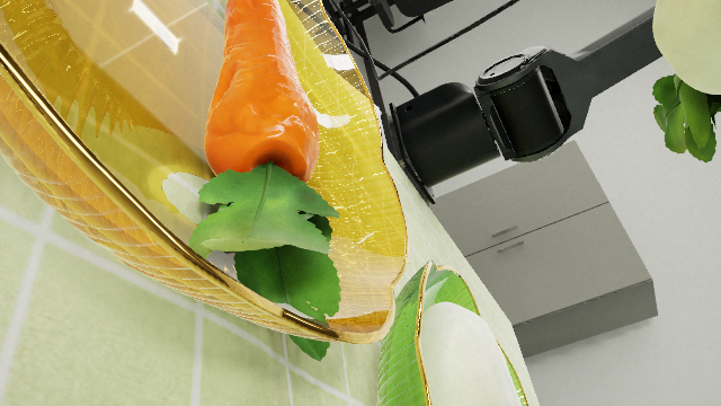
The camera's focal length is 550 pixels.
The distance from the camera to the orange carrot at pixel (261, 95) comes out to 17.8 cm.
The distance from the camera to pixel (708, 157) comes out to 25.9 cm.
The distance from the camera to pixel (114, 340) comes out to 12.2 cm.
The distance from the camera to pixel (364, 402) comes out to 23.3 cm.
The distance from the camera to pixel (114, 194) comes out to 8.4 cm.
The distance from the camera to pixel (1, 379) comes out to 9.7 cm.
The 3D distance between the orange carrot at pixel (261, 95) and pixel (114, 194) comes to 10.0 cm.
